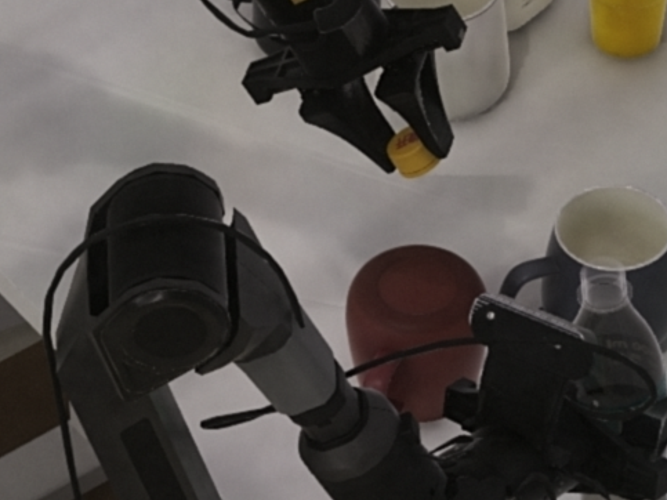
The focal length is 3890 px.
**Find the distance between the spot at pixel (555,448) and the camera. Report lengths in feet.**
7.2 feet

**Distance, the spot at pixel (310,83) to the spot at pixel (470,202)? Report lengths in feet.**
1.3 feet

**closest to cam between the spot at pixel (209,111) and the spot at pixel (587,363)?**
The spot at pixel (587,363)

